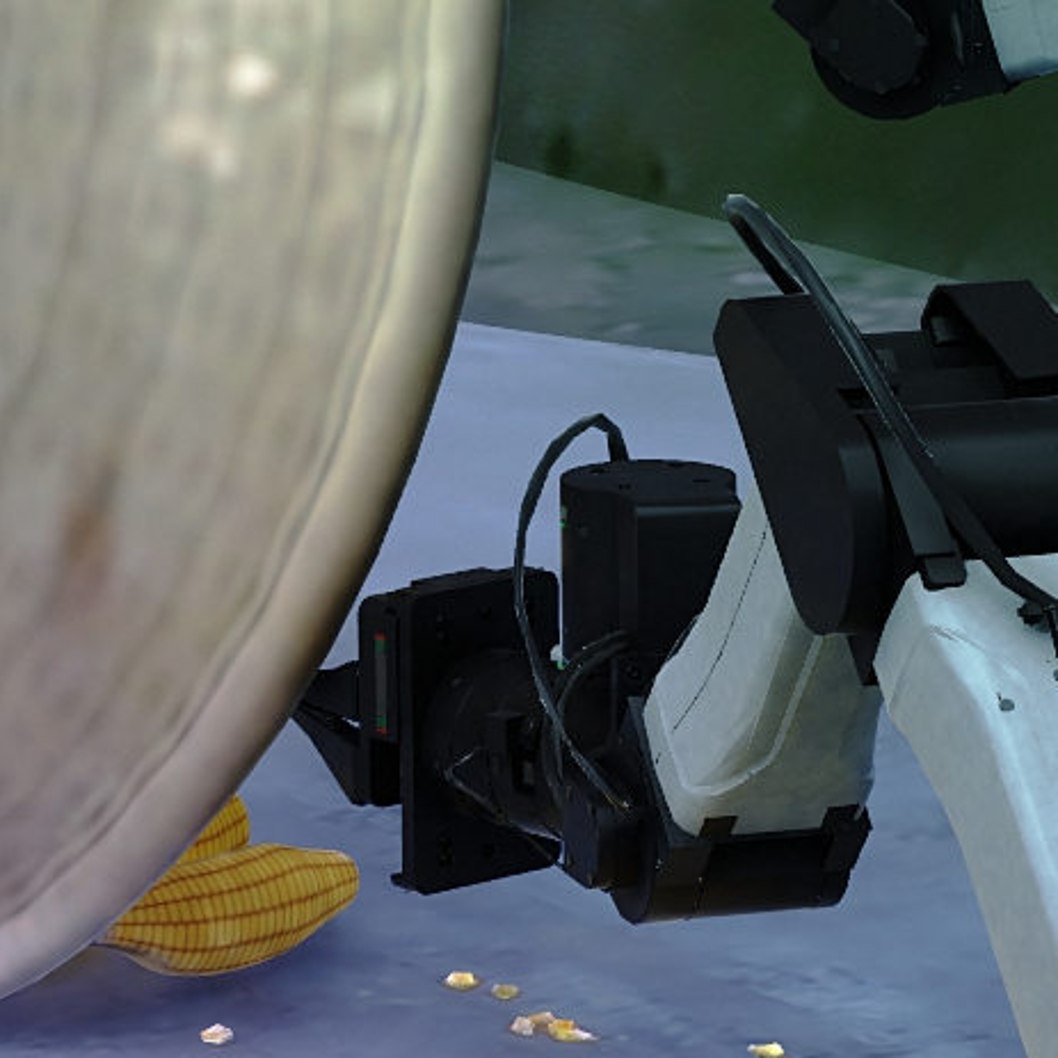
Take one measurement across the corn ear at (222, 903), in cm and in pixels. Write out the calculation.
Physical size ≈ 4.3 cm
Endpoints: (210, 854), (239, 968)
Size in pixels = √((239 - 210)² + (968 - 854)²) = 118 px
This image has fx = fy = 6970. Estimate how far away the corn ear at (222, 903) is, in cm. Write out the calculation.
Distance = focal length × physical size / size in pixels = 6970 × 4.3 / 118 = 254.0 cm
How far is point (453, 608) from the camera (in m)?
2.299
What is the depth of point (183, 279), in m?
2.317
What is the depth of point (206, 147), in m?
2.319
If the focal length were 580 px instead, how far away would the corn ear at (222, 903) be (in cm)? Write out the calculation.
Distance = focal length × physical size / size in pixels = 580 × 4.3 / 118 = 21.1 cm
